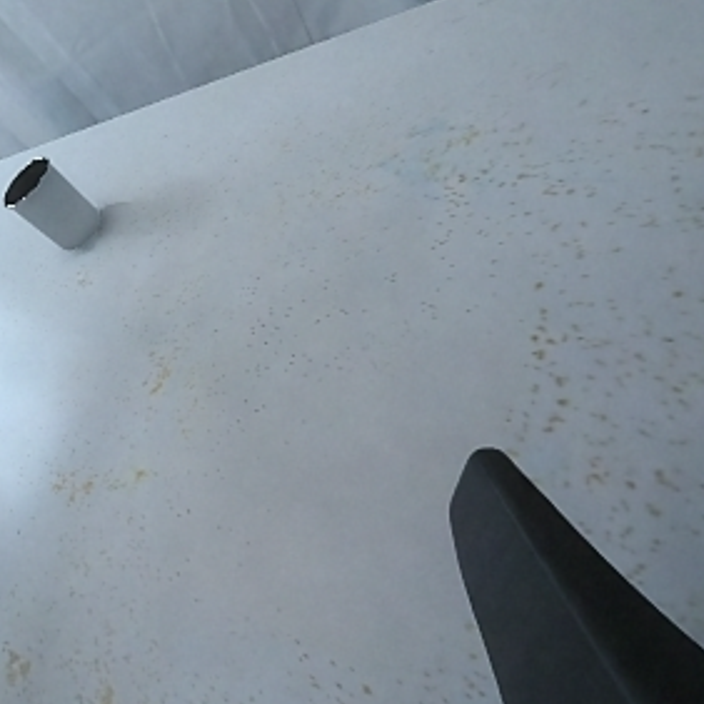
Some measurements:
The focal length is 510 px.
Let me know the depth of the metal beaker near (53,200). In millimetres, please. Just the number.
497

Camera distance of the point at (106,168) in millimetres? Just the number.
615

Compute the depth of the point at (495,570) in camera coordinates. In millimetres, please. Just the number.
89

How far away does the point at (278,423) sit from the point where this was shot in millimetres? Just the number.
328

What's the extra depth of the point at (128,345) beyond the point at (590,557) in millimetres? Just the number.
346

